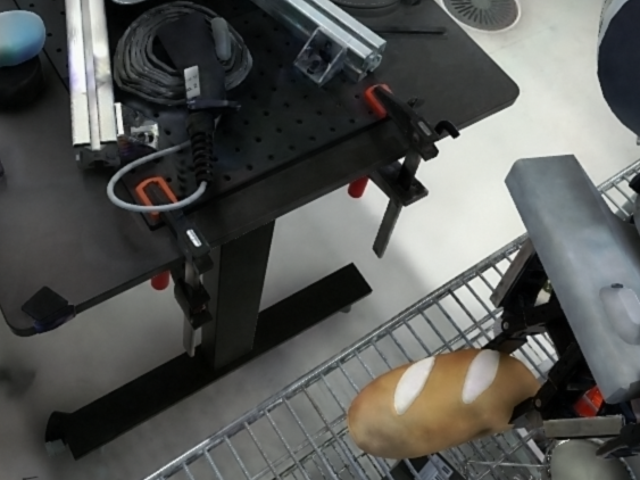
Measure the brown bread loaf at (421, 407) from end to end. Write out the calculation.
Physical span ≈ 13.7 cm
Edges: (349, 430), (532, 373)
Span in pixels = √((532 − 349)² + (430 − 373)²) = 192 px
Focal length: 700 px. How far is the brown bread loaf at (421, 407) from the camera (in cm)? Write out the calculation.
Distance = focal length × physical span ÷ span in pixels = 700 × 13.7 ÷ 192 = 49.9 cm
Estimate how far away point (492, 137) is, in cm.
176.7
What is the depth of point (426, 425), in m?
0.47
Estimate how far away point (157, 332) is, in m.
1.36
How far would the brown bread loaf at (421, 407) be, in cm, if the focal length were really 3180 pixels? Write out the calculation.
Distance = focal length × physical span ÷ span in pixels = 3180 × 13.7 ÷ 192 = 226.9 cm
